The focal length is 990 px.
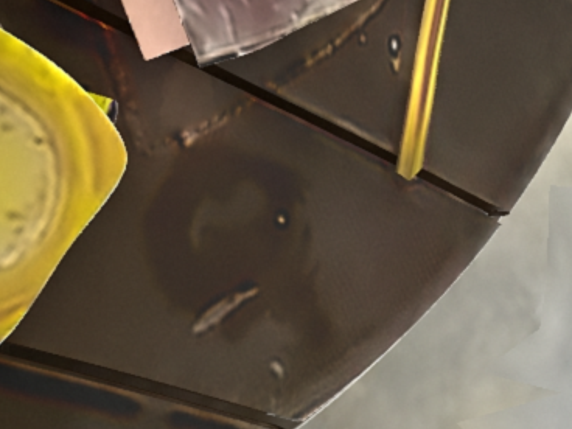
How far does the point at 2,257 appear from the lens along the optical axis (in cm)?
23.6

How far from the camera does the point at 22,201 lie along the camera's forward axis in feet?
0.783

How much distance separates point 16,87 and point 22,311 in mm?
54

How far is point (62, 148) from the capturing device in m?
0.243

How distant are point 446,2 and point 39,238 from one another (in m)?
0.193

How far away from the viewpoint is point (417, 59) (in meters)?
0.360

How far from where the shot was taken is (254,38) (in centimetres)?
28.0

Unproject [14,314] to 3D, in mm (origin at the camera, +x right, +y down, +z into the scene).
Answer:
(-65, 24, 240)

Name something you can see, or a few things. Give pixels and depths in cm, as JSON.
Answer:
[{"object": "yellow strip", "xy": [422, 80], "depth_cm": 36.2}]

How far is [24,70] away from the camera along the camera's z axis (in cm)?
23.7

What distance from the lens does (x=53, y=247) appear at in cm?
24.3

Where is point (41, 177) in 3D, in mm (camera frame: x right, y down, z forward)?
(-59, -9, 241)

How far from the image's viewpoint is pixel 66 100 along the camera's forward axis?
0.243 metres
